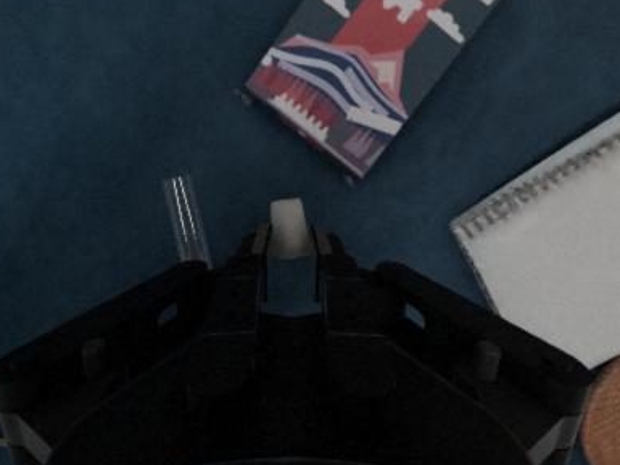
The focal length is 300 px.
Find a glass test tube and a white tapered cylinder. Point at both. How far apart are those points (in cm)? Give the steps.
Glass test tube: at (176, 195), depth ≈ 19.8 cm
White tapered cylinder: at (287, 224), depth ≈ 14.6 cm
Offset in the image plane ≈ 7.4 cm
Depth offset = 19.8 − 14.6 = 5.2 cm
Distance = √(offset in the image plane² + depth offset²) = √(7.4² + 5.2²) = 9.0 cm
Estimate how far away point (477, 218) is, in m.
0.214
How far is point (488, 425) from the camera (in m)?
0.055
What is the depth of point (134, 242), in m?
0.223
